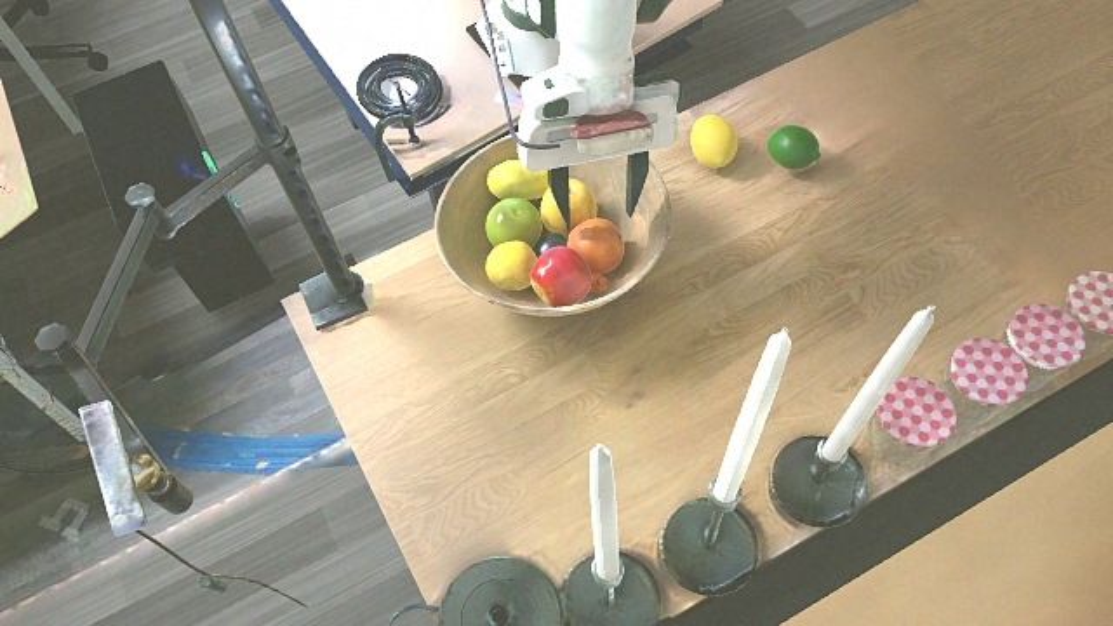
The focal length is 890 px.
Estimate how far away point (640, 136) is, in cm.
103.5
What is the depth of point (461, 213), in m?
1.241
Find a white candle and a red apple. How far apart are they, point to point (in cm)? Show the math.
White candle: at (736, 447), depth: about 77.4 cm
Red apple: at (553, 272), depth: about 113.2 cm
Difference in the image plane: about 23.3 cm
Depth difference = 113.2 - 77.4 = 35.8 cm
Straight-line distance = sqrt(difference in the image plane^2 + depth difference^2) = sqrt(23.3^2 + 35.8^2) = 42.7 cm
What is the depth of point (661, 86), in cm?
107.9
